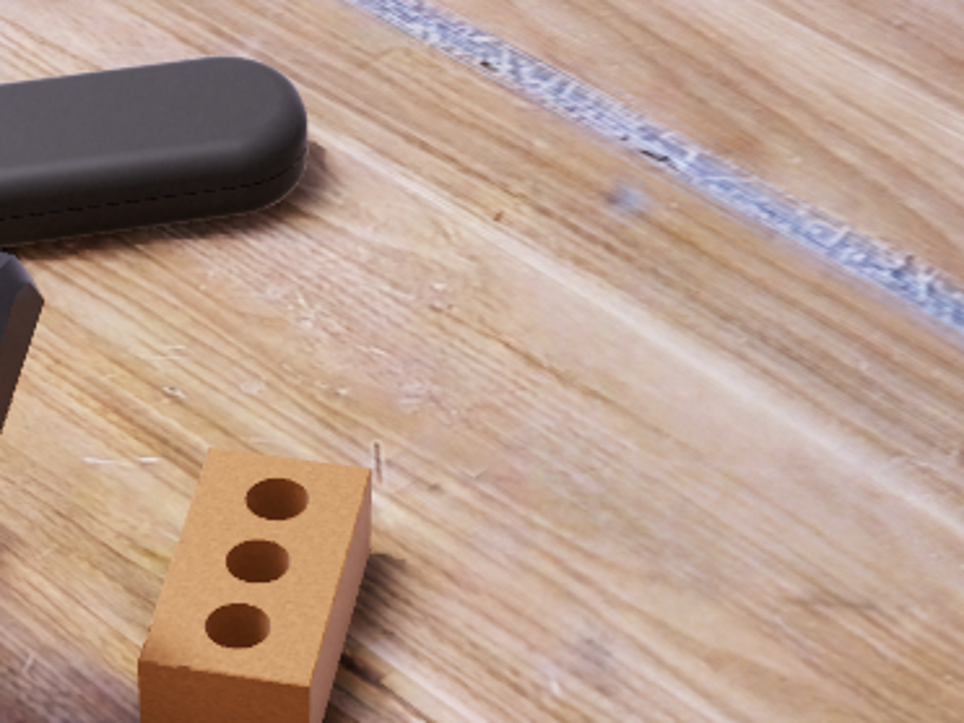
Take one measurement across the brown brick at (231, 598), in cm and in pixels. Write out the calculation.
Actual span ≈ 6.0 cm
Edge pixels: (166, 580), (347, 630)
Apparent span = √((347 - 166)² + (630 - 580)²) = 188 px
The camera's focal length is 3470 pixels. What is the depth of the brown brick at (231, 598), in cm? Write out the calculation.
Distance = focal length · actual span / apparent span = 3470 · 6.0 / 188 = 110.7 cm
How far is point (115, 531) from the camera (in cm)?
111.4
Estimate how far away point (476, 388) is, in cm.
115.8
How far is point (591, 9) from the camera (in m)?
1.314
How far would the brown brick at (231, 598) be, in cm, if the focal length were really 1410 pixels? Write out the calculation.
Distance = focal length · actual span / apparent span = 1410 · 6.0 / 188 = 45.0 cm
